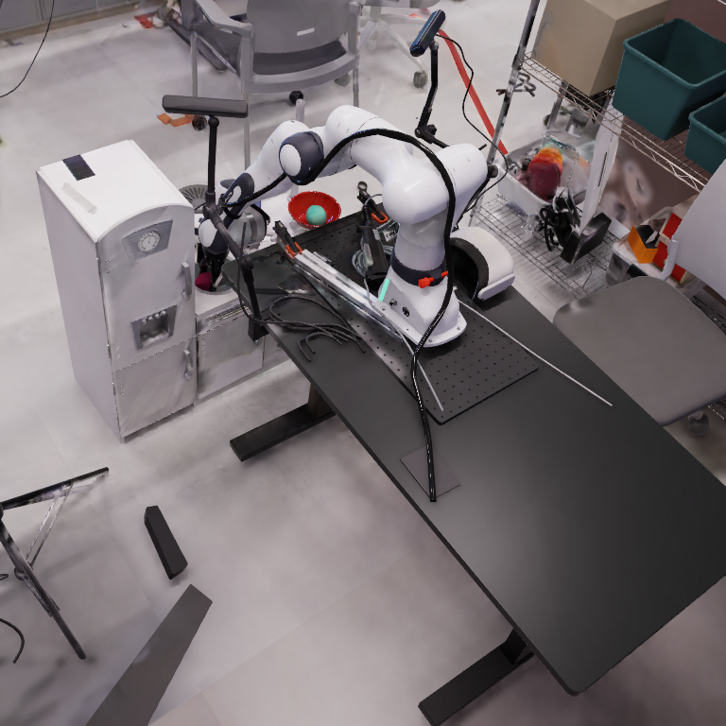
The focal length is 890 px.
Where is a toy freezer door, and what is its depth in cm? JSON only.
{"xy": [153, 375], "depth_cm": 249.5}
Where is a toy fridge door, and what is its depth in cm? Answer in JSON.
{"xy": [154, 260], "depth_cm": 217.1}
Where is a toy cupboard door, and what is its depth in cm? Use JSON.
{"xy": [238, 354], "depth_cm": 269.8}
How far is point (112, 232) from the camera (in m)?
2.021
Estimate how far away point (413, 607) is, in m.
2.435
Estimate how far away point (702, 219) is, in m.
2.566
